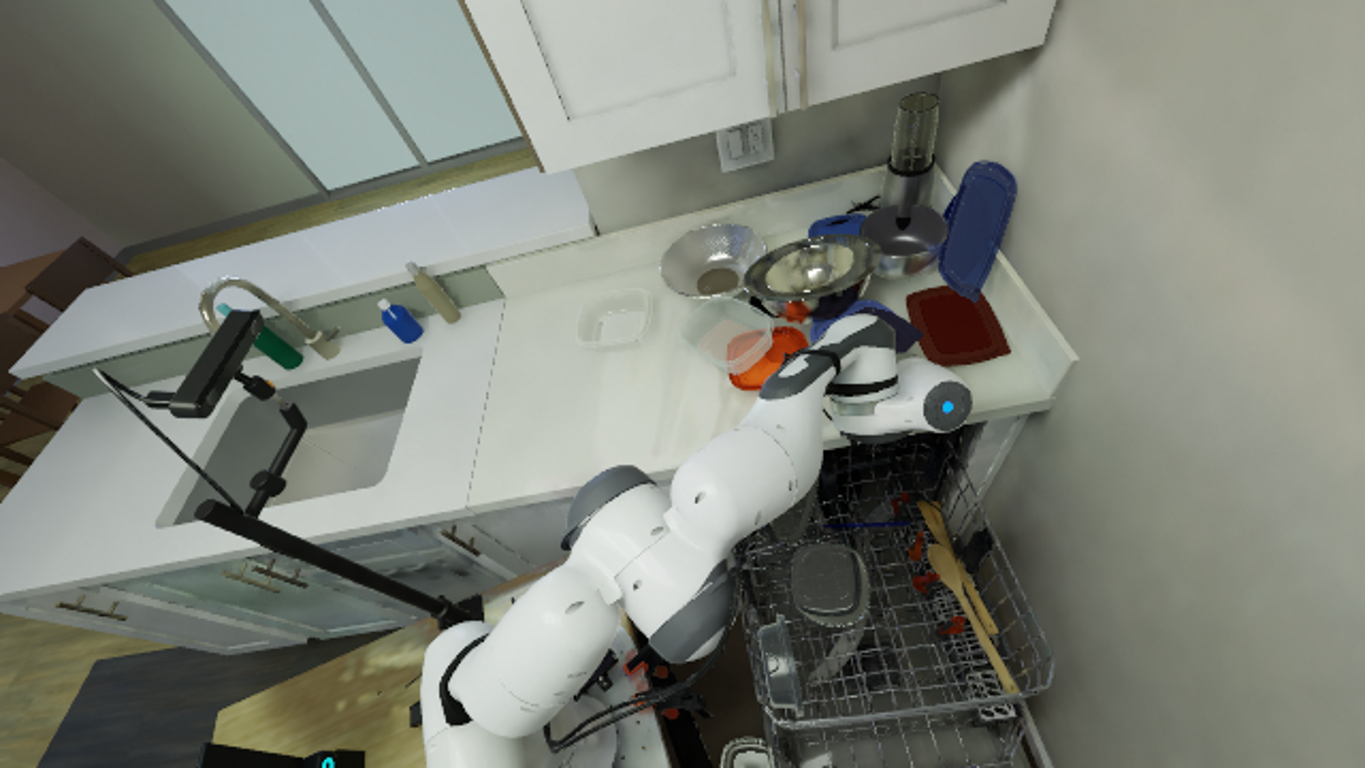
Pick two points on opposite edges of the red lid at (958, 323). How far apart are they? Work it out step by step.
Real span ≈ 15.3 cm
Edge pixels: (923, 336), (993, 312)
Apparent span = sqrt((993 - 923)^2 + (336 - 312)^2) = 74 px
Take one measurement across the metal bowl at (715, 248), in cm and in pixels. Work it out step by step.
Real span ≈ 21.7 cm
Edge pixels: (687, 296), (734, 224)
Apparent span = sqrt((734 - 687)^2 + (296 - 224)^2) = 86 px
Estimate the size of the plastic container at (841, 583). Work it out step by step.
Real span ≈ 16.7 cm
Edge pixels: (830, 544), (830, 626)
Apparent span = 626 - 544 = 82 px
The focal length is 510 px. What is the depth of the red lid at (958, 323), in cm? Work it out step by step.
Depth = focal length * real span / apparent span = 510 * 15.3 / 74 = 105.4 cm
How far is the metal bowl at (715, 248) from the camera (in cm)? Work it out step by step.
Depth = focal length * real span / apparent span = 510 * 21.7 / 86 = 128.7 cm
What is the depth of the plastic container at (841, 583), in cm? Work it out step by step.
Depth = focal length * real span / apparent span = 510 * 16.7 / 82 = 103.9 cm
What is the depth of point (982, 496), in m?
1.308
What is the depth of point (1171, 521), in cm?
70.2
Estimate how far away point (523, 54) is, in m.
0.705
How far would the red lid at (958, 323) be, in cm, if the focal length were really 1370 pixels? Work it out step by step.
Depth = focal length * real span / apparent span = 1370 * 15.3 / 74 = 283.3 cm
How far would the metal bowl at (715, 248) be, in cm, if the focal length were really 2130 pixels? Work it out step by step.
Depth = focal length * real span / apparent span = 2130 * 21.7 / 86 = 537.5 cm
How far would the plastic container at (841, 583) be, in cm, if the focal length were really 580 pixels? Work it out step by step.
Depth = focal length * real span / apparent span = 580 * 16.7 / 82 = 118.1 cm
